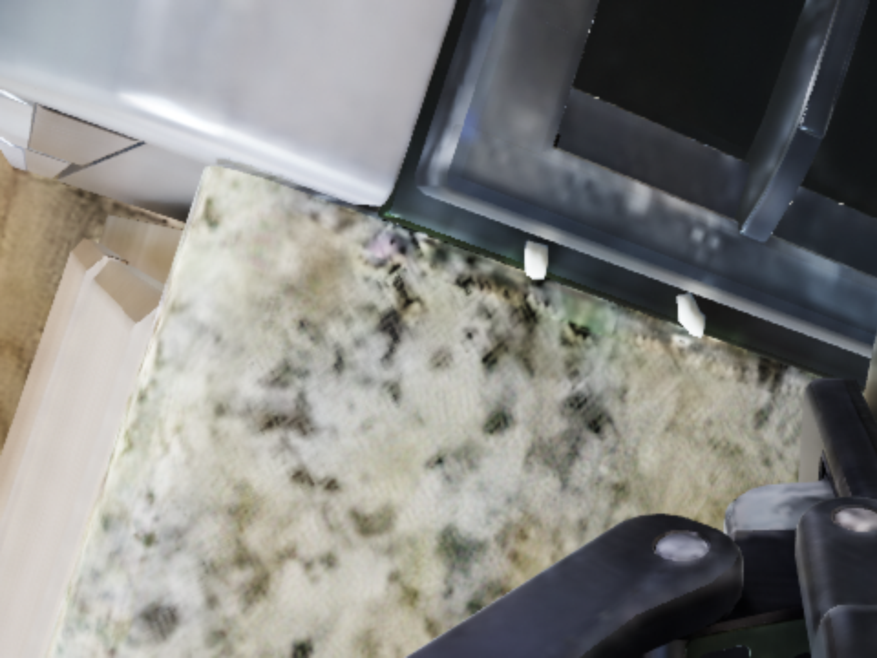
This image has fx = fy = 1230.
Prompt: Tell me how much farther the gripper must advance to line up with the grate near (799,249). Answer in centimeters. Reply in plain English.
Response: That'd be 8.5 centimetres.

